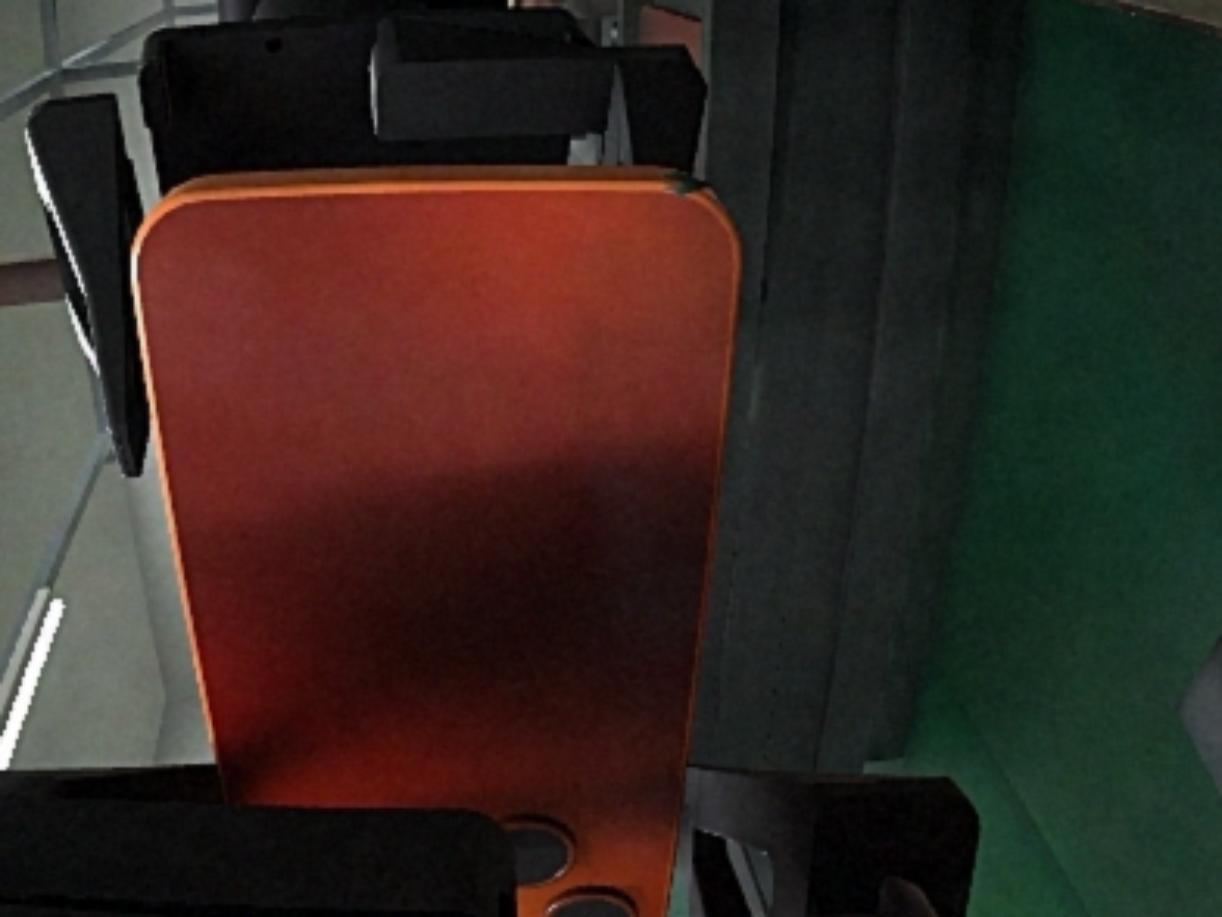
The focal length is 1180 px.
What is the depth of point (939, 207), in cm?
53.9
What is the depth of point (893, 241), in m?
0.546
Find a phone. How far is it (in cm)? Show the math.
Position in the image: (525, 581)
Edge pixels: (175, 545), (713, 545)
Apparent span = 713 − 175 = 538 px
Physical span ≈ 7.7 cm
Distance = focal length × physical span ÷ apparent span = 1180 × 7.7 ÷ 538 = 16.9 cm
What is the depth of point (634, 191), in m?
0.139
